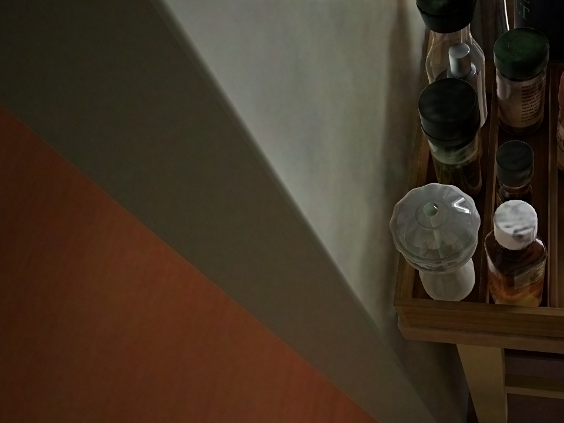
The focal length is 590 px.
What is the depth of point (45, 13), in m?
0.20
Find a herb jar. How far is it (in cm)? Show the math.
Location: (520, 103)
Opposite edges: (496, 81), (545, 81)
Size in pixels = 545 − 496 = 49 px
Physical size ≈ 4.4 cm
Distance = focal length × physical size / size in pixels = 590 × 4.4 / 49 = 53.0 cm
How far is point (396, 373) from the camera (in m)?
0.61
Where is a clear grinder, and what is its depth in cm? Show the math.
Location: (422, 218)
Opposite edges: (393, 237), (477, 245)
Size in pixels = √((477 − 393)² + (245 − 237)²) = 84 px
Physical size ≈ 6.6 cm
Distance = focal length × physical size / size in pixels = 590 × 6.6 / 84 = 46.4 cm
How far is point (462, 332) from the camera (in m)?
0.52
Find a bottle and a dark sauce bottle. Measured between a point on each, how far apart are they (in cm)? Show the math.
Bottle: at (510, 269), depth ≈ 42.2 cm
Dark sauce bottle: at (519, 168), depth ≈ 40.4 cm
Difference in the image plane ≈ 7.2 cm
Depth difference = 42.2 − 40.4 = 1.8 cm
Distance = √(difference in the image plane² + depth difference²) = √(7.2² + 1.8²) = 7.4 cm
